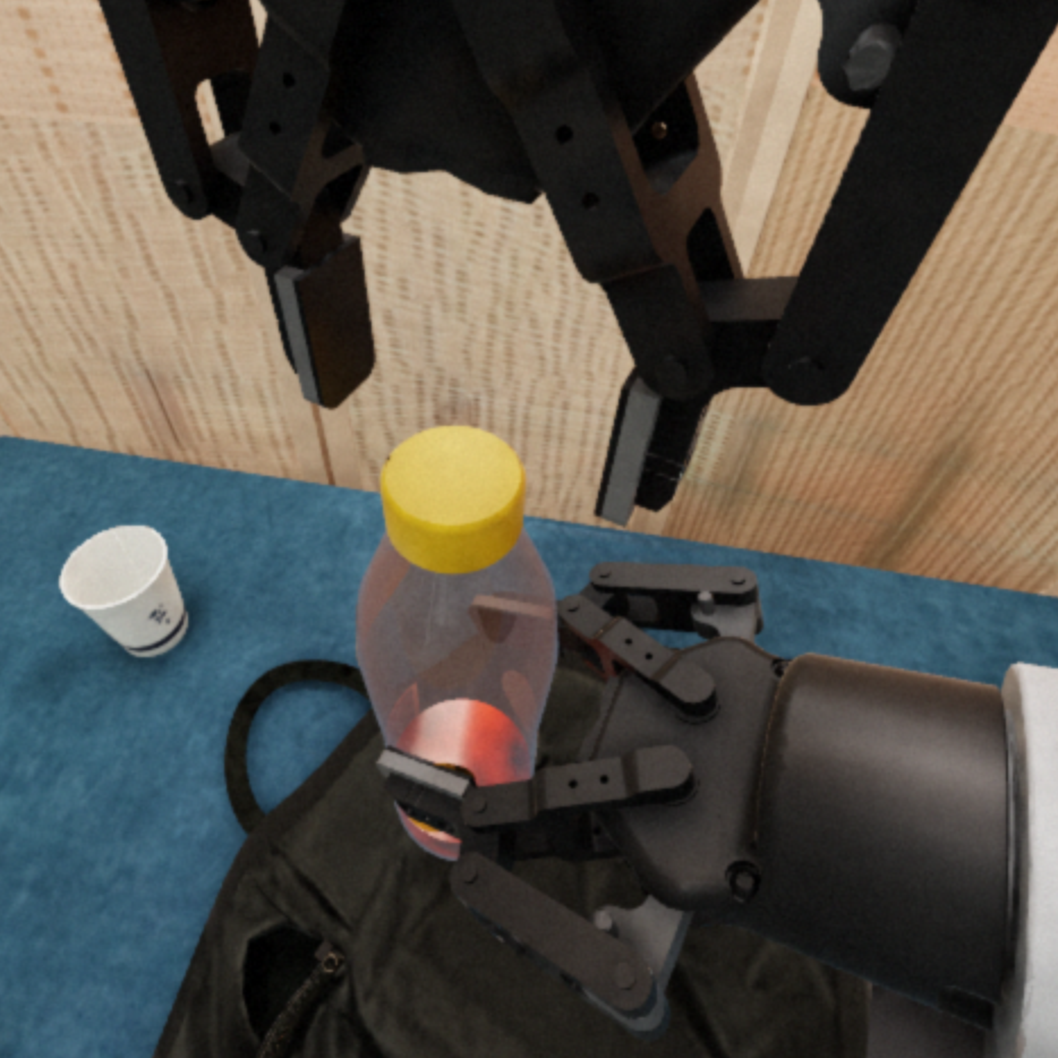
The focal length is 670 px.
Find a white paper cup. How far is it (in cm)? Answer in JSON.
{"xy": [107, 562], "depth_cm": 52.7}
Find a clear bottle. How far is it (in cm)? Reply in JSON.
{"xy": [474, 560], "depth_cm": 16.2}
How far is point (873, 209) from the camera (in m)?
0.08
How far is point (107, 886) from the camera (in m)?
0.43
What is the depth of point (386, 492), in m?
0.16
